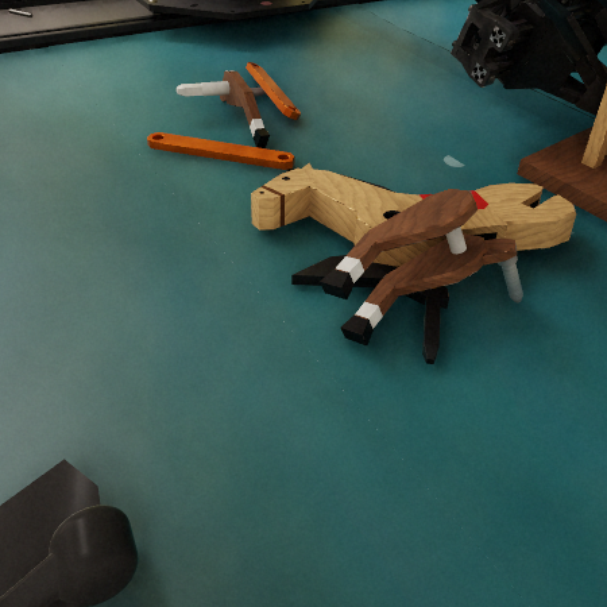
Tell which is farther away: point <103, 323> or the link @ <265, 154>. the link @ <265, 154>
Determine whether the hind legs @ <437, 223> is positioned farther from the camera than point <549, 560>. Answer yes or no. yes
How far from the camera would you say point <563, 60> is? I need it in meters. ~0.369 metres
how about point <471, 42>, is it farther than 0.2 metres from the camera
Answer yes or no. yes
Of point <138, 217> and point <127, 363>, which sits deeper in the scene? point <138, 217>
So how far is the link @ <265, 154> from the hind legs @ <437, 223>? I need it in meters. ~0.171 metres
